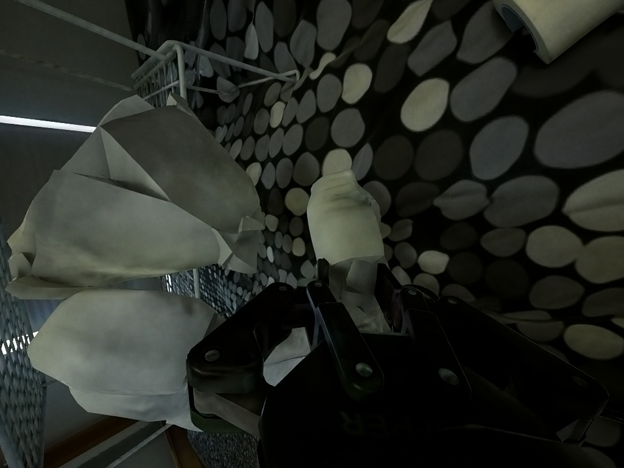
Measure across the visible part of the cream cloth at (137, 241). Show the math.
Real span ≈ 17.8 cm
Edge pixels: (81, 406), (185, 100)
Apparent span = √((185 − 81)² + (406 − 100)²) = 323 px
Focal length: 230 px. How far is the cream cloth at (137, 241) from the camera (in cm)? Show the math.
Distance = focal length × real span / apparent span = 230 × 17.8 / 323 = 12.7 cm
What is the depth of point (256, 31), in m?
0.385
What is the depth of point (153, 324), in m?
0.092
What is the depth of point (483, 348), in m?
0.102
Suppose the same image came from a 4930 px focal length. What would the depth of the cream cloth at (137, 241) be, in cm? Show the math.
Distance = focal length × real span / apparent span = 4930 × 17.8 / 323 = 271.7 cm
